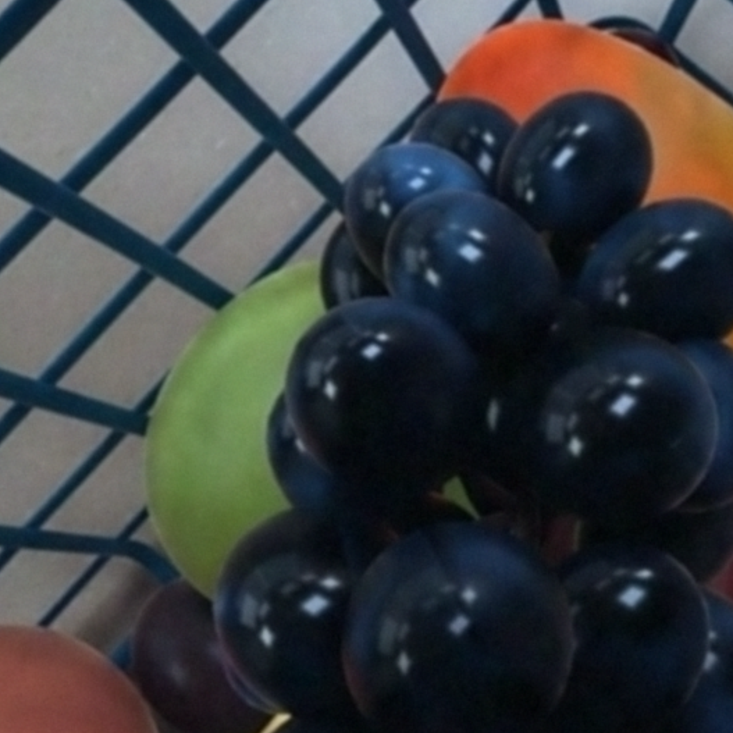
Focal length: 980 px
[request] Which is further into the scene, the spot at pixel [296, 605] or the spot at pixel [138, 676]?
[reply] spot at pixel [138, 676]
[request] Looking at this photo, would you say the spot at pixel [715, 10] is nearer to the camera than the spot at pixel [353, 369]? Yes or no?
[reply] no
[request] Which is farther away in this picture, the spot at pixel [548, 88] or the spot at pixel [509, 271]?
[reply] spot at pixel [548, 88]
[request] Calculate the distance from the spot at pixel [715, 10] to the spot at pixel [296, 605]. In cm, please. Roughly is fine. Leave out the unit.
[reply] 21
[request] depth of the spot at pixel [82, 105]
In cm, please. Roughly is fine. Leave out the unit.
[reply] 26
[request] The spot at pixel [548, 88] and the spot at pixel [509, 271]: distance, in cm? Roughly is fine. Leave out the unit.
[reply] 10
